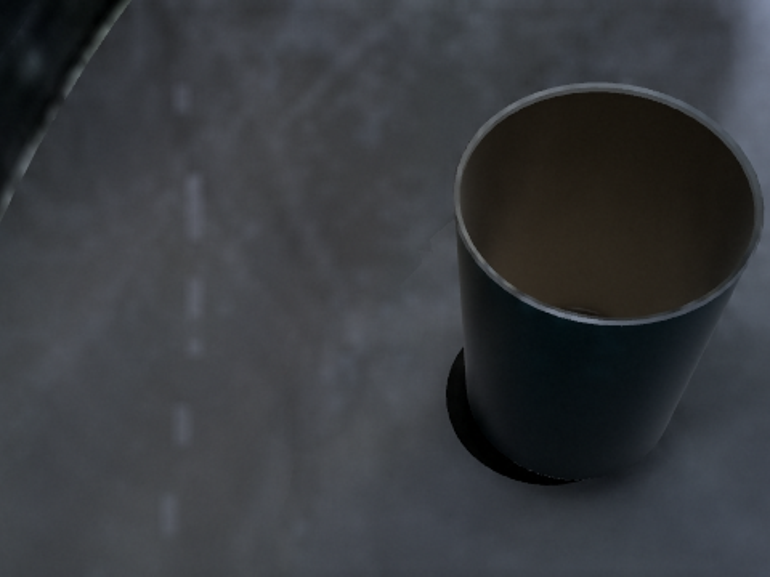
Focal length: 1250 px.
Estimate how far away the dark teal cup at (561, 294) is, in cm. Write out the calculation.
Real size ≈ 11.2 cm
Edges: (487, 440), (664, 94)
Apparent size = √((664 − 487)² + (440 − 94)²) = 389 px
Depth = focal length × real size ÷ apparent size = 1250 × 11.2 ÷ 389 = 36.0 cm
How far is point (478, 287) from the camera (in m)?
0.311
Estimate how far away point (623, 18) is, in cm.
42.5
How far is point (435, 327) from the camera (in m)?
0.409
